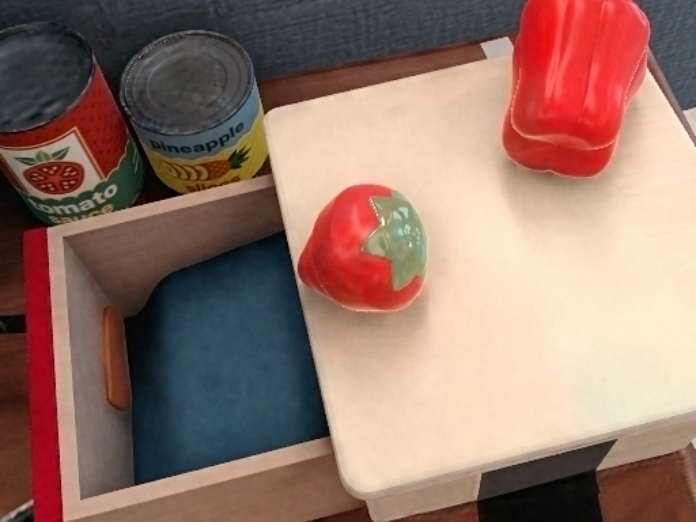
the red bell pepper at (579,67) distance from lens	0.256 m
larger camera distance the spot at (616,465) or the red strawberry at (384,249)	The spot at (616,465)
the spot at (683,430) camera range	0.303 m
